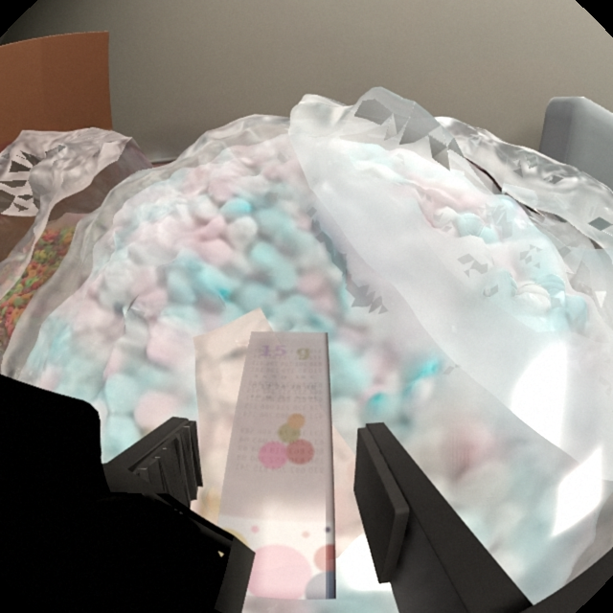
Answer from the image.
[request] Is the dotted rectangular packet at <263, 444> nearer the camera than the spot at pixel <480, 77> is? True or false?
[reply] true
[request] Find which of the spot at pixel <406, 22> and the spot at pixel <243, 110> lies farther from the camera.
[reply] The spot at pixel <243, 110>, by depth.
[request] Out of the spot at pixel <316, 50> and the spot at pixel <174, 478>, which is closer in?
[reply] The spot at pixel <174, 478>, I think.
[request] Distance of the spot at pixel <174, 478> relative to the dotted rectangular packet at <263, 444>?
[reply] Roughly 4.9 cm.
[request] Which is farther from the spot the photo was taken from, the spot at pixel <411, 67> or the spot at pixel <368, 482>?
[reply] That would be the spot at pixel <411, 67>.
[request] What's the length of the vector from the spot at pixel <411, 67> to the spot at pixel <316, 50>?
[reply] Around 34.1 cm, point to point.
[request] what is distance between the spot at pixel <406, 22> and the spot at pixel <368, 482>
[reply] The distance is about 114.7 cm.
